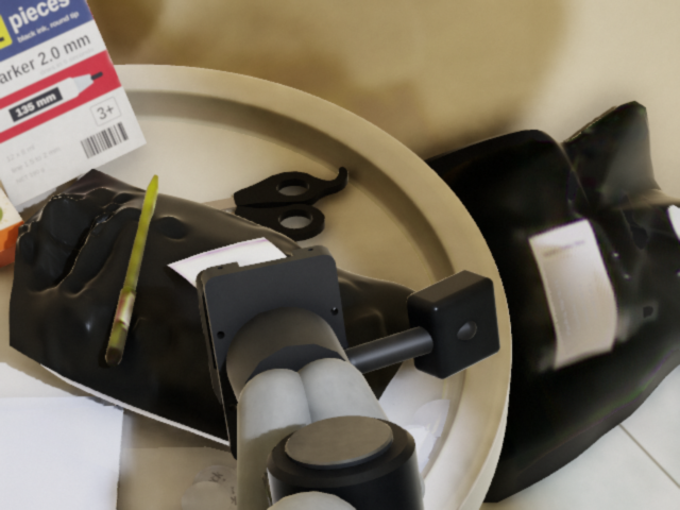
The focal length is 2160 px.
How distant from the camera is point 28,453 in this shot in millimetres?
1168

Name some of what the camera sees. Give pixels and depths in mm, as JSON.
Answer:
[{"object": "yellow-green stick", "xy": [120, 319], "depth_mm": 1164}, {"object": "black scissors", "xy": [267, 202], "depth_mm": 1294}]

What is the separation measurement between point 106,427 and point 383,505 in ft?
1.05

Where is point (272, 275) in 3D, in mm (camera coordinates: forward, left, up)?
(1044, 33, -10)

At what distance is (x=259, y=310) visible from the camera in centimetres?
104.9

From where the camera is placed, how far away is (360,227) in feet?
4.22

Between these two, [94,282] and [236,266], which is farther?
[94,282]

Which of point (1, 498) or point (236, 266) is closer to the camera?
point (236, 266)

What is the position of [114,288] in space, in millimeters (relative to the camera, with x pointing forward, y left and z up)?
(1185, 124, -18)

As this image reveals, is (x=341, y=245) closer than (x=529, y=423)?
Yes

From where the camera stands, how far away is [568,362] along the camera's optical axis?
1719 millimetres

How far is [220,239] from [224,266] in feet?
0.54

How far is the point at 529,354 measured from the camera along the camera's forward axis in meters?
1.70

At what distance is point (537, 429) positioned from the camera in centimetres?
171.9

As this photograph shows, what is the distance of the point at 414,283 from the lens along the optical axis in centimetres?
125.5

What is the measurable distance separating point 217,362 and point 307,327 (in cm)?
5.4

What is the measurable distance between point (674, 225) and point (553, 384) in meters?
0.18

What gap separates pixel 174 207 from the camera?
1239 millimetres
